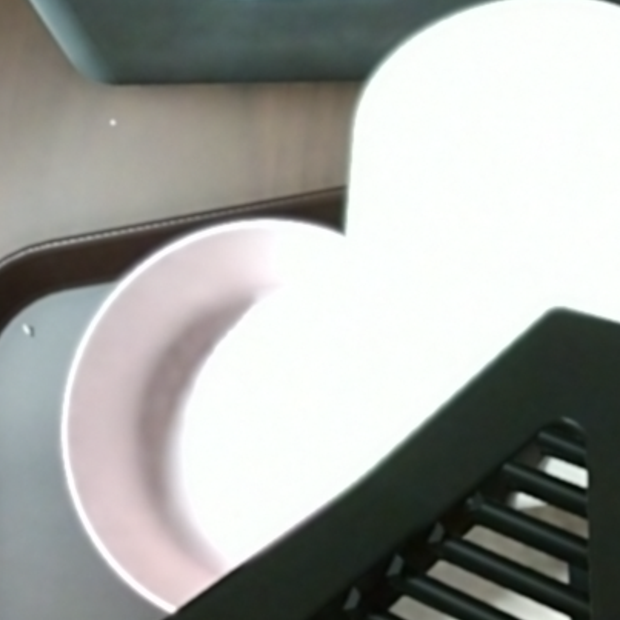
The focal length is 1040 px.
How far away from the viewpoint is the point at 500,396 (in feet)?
0.375

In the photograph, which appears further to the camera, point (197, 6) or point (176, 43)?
point (176, 43)

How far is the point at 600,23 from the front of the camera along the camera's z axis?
6.14 inches

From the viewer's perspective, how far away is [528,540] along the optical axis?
0.354 ft

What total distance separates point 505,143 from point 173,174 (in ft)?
0.841

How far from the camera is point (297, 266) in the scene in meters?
0.341

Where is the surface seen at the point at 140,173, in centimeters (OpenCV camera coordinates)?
(-6.4, -5.2, 38.7)

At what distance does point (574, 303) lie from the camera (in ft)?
0.411

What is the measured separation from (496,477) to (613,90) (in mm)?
65

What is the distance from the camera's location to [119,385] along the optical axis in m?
0.340

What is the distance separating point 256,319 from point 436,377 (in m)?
0.234

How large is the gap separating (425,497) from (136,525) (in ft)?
0.768

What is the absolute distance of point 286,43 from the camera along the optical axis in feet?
1.177

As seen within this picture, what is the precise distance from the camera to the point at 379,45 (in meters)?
0.357

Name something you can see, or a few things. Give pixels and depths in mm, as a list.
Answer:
- grey dishwasher rack [233, 14]: 342 mm

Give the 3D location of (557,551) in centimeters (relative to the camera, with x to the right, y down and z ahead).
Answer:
(2.4, 2.3, 10.5)
